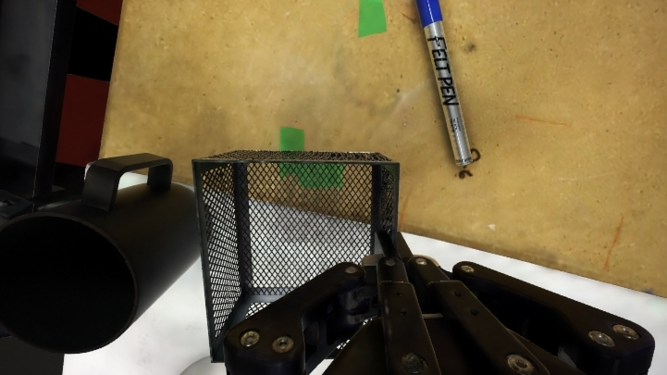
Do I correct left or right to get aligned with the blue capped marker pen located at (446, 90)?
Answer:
Right
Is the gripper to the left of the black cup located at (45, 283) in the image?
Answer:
No
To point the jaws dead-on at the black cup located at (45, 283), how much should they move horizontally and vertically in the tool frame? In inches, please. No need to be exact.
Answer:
Left: 8 inches, then down: 1 inch
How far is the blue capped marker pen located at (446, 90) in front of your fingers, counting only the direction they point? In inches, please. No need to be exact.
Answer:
3 inches
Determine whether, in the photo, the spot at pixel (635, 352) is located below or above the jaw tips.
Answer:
Below
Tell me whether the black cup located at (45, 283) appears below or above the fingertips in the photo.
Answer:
Below
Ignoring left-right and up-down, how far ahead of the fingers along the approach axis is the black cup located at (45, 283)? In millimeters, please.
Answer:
8 millimeters
